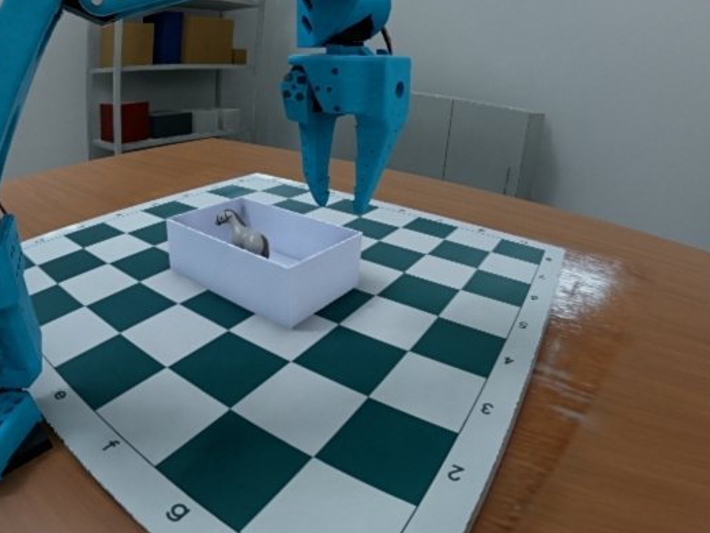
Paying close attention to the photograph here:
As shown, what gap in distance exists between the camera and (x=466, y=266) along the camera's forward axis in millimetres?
437

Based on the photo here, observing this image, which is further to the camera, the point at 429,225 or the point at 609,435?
the point at 429,225

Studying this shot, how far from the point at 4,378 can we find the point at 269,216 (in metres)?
0.280

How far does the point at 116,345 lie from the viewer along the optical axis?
0.879ft

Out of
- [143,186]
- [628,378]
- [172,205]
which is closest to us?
[628,378]

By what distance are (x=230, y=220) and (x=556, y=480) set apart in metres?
0.310

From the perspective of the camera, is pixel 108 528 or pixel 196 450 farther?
pixel 196 450

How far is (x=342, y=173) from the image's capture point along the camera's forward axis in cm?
77.8

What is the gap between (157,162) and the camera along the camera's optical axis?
0.779 m

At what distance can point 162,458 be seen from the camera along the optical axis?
19.1cm

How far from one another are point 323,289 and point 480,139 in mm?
1947

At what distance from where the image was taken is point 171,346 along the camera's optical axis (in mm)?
276

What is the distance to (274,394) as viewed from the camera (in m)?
0.246

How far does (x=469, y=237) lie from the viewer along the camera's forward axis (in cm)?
51.6

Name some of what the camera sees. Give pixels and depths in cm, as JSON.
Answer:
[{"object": "white box", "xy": [334, 251], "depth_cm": 33.1}]

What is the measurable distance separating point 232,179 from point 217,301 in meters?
0.405

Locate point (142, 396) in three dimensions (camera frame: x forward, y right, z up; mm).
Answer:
(229, -125, -76)

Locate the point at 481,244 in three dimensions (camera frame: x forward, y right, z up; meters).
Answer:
(0.498, 0.148, 0.025)
